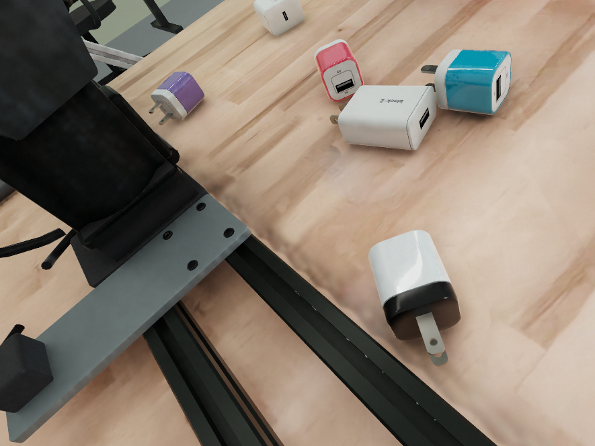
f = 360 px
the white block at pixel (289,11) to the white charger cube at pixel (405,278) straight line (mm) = 367
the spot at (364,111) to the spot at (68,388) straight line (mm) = 212
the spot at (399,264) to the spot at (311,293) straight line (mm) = 43
